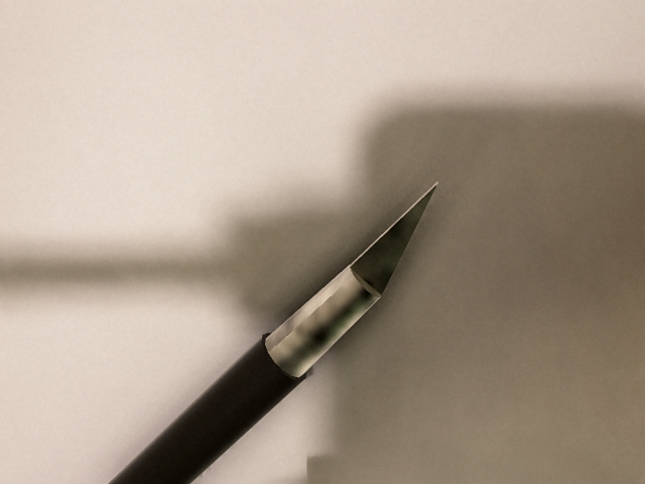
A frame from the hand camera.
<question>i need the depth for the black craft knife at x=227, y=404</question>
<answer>0.099 m</answer>
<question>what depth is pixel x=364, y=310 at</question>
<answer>0.096 m</answer>
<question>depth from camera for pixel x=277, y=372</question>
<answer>0.097 m</answer>
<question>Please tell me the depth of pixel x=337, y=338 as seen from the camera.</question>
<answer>0.097 m</answer>
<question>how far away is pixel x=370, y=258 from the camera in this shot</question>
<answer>0.095 m</answer>
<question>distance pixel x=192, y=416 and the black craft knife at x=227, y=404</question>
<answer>0.006 m</answer>
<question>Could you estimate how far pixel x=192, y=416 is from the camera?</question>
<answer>0.102 m</answer>
